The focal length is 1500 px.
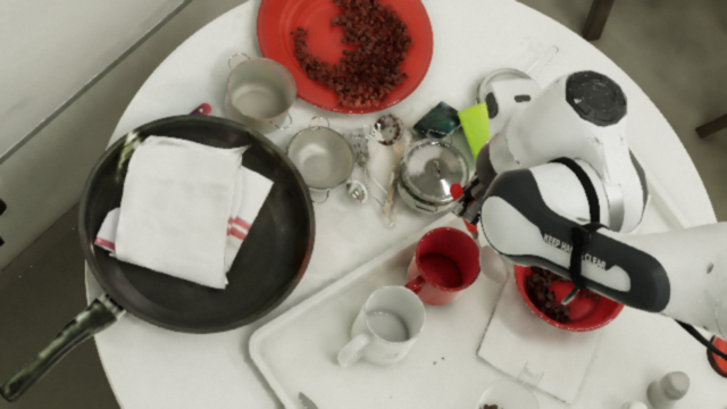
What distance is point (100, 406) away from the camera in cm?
264.5

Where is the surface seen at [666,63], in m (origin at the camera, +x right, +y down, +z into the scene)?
(0.637, -0.298, 3.152)

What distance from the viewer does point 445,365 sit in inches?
79.25

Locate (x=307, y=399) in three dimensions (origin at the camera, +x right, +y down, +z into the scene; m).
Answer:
(-0.073, 0.254, 1.955)

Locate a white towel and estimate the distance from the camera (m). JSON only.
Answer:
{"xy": [187, 184], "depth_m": 1.949}

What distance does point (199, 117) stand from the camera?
2.030 m

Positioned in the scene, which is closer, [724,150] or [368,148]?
[368,148]

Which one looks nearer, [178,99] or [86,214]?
[86,214]

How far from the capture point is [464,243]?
6.626ft

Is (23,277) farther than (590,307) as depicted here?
Yes

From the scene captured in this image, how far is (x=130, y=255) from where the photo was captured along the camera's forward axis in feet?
6.422

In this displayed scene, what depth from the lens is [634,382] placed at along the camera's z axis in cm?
205.4

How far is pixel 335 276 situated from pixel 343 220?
0.275 feet

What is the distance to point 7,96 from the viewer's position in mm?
2042

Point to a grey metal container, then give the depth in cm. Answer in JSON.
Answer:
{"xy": [259, 86], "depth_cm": 212.9}

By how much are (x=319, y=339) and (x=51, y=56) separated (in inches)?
21.27

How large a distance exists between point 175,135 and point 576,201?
70.1 cm

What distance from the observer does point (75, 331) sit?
186.6 cm

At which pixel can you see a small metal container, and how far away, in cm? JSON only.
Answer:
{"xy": [318, 144], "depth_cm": 209.8}

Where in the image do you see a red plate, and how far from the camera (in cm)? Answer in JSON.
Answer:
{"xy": [281, 21], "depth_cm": 216.5}

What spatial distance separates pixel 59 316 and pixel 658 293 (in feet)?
5.035
